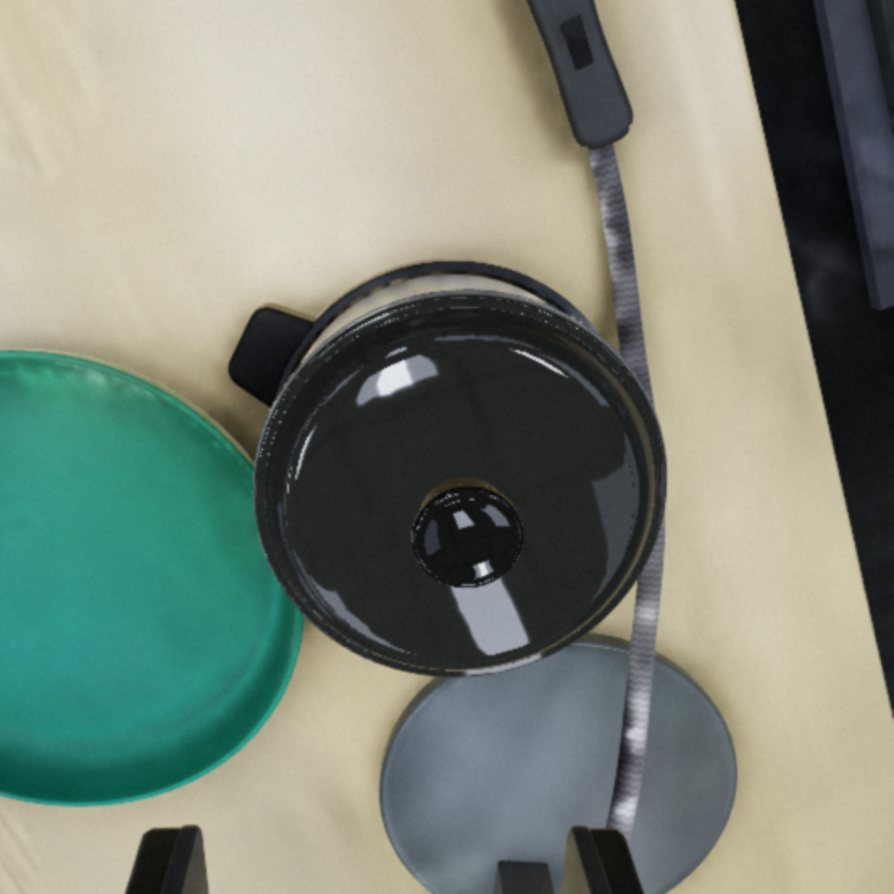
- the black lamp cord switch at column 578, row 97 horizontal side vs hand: Right.
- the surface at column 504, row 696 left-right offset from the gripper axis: Right 49 millimeters.
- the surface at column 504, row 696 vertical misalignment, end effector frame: Down 119 millimeters.
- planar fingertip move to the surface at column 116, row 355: Left 92 millimeters / up 15 millimeters.
